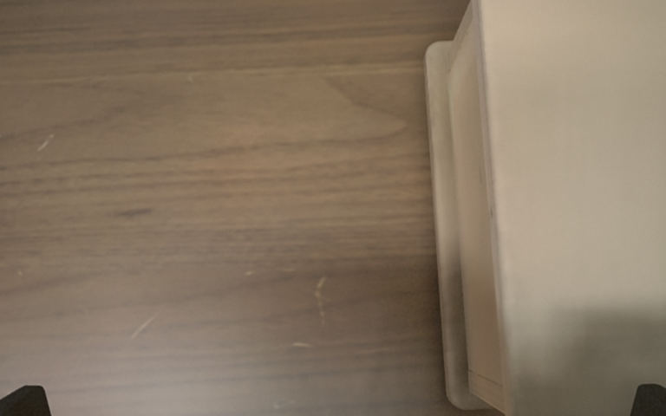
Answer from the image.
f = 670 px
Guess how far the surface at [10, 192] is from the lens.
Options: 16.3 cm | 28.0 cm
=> 28.0 cm
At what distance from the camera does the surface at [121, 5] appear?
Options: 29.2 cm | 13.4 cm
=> 29.2 cm
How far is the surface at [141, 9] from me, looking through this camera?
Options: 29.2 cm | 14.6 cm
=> 29.2 cm
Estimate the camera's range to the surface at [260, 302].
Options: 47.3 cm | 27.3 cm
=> 27.3 cm
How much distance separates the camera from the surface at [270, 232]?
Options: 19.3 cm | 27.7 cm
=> 27.7 cm
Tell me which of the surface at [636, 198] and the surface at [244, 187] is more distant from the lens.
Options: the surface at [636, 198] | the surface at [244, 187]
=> the surface at [244, 187]
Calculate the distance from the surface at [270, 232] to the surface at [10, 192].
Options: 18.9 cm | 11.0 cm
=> 11.0 cm
